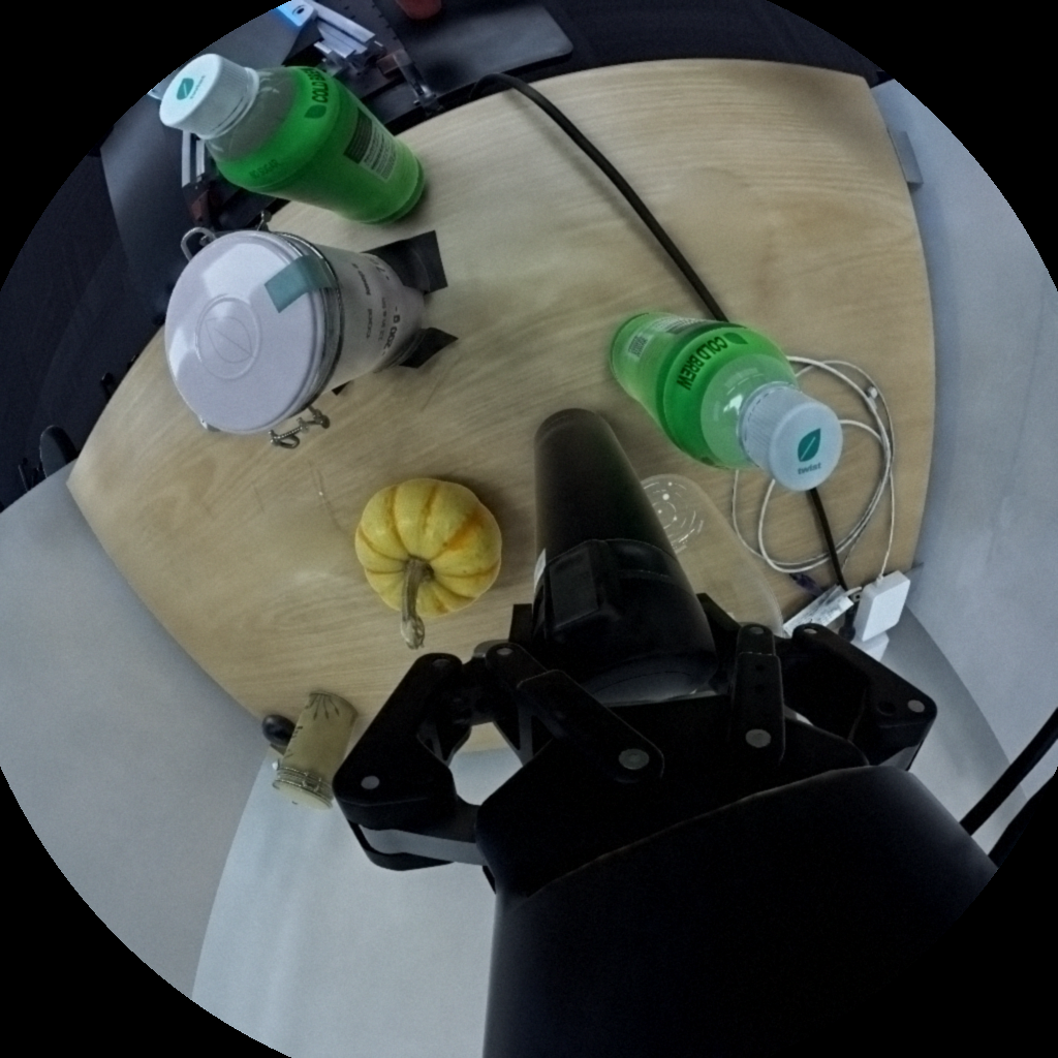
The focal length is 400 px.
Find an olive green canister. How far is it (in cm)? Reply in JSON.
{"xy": [300, 782], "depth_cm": 39.5}
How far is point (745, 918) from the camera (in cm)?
1.8
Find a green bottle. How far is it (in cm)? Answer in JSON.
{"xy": [722, 368], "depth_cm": 12.4}
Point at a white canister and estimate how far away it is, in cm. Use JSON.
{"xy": [267, 359], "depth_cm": 12.5}
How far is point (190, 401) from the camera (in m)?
0.131
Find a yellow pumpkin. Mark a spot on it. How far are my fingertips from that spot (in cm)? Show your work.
Where the fingertips would meet: at (610, 614), depth ≈ 16.4 cm
Yellow pumpkin: at (405, 547), depth ≈ 29.5 cm
Ahead = object depth − fingertip depth = 29.5 − 16.4 = 13.1 cm
Right of the fingertips ≈ -12.8 cm
Down from the fingertips ≈ -2.2 cm
Total distance = √(ahead² + right² + down²) = √(13.1² + (-12.8)² + (-2.2)²) = 18.4 cm
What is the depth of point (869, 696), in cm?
6.7
